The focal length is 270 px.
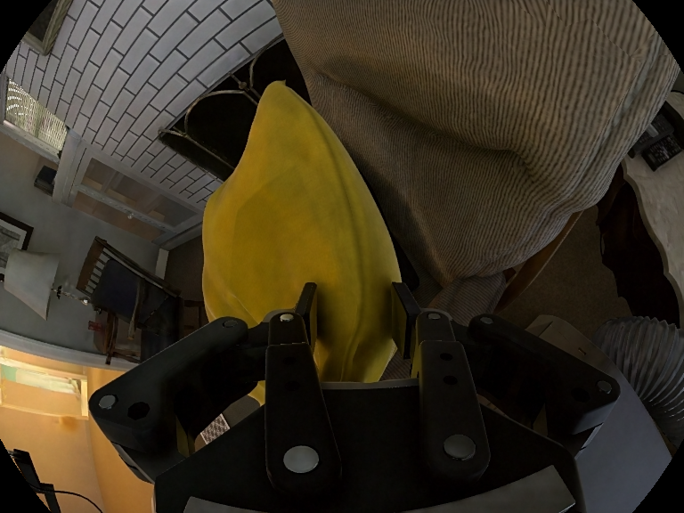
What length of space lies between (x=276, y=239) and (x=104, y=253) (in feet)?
4.16

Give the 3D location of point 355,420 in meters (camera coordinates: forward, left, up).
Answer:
(0.047, -0.003, -0.033)

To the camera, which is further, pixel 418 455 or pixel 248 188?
pixel 248 188

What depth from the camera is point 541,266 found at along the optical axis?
27.3 cm

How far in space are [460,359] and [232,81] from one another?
4.705ft

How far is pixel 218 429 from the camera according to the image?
2.366ft

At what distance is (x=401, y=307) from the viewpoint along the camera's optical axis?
106 millimetres

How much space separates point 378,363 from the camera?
0.346ft

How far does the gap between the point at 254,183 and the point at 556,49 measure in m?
0.23

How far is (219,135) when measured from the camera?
1.24m

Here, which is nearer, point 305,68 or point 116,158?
point 305,68

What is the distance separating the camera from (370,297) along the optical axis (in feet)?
0.34

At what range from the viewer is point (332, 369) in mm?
82

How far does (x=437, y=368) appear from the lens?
2.12 inches

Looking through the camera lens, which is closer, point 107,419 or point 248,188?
point 107,419

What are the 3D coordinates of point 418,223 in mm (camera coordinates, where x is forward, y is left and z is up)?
(446, -132, 58)

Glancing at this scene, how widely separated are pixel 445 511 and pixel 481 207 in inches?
11.58
